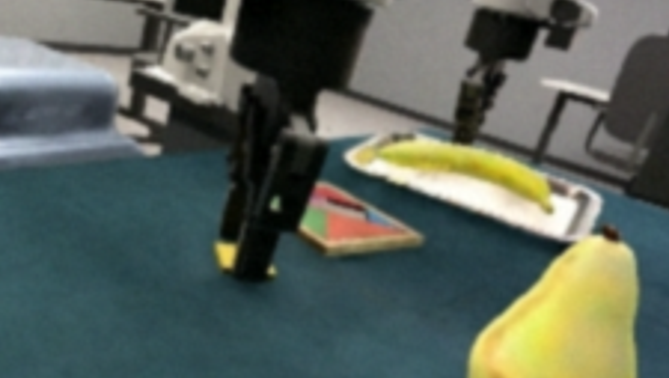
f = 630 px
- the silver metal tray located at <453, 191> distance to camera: 0.732 metres
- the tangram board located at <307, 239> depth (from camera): 0.475 metres
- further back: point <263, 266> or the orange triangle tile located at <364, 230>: the orange triangle tile located at <364, 230>
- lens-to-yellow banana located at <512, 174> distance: 0.748 metres
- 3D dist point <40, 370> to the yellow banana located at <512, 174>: 0.598 metres
